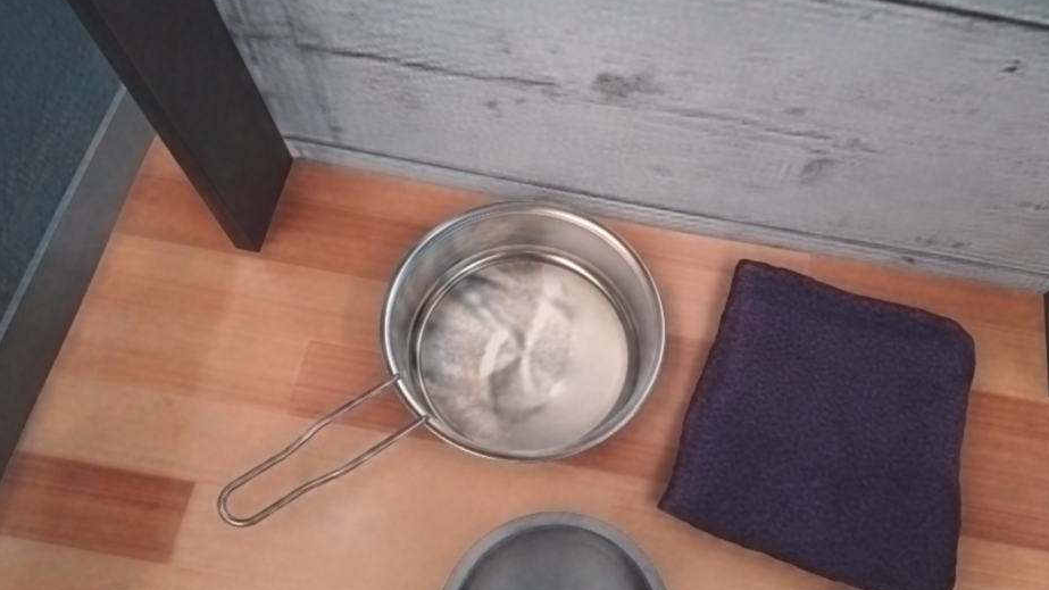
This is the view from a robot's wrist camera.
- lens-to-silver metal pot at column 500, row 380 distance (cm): 26.2
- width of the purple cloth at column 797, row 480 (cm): 10.0
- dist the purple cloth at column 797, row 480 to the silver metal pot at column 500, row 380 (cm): 11.5
